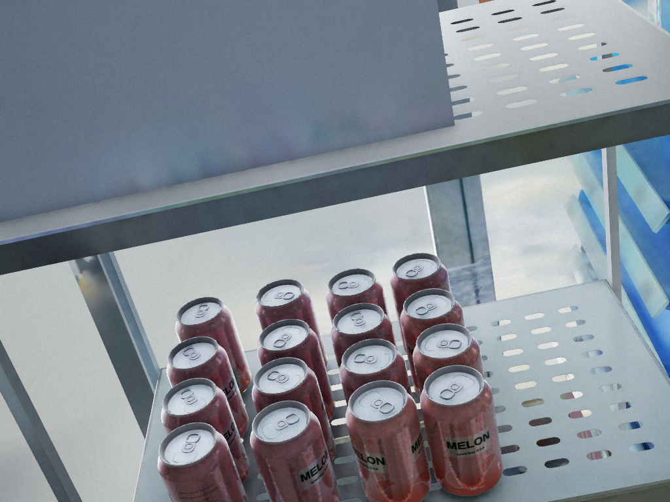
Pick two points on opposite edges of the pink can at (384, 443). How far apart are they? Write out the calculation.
Actual size ≈ 6.3 cm
Edges: (353, 450), (422, 436)
Size in the image = √((422 − 353)² + (450 − 436)²) = 70 px
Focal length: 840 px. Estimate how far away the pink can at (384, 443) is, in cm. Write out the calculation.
Distance = focal length × actual size ÷ size in the image = 840 × 6.3 ÷ 70 = 75.6 cm
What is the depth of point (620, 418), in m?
0.816
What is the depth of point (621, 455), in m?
0.776
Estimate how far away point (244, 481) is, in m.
0.836
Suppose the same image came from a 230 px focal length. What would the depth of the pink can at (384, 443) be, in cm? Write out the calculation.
Distance = focal length × actual size ÷ size in the image = 230 × 6.3 ÷ 70 = 20.7 cm
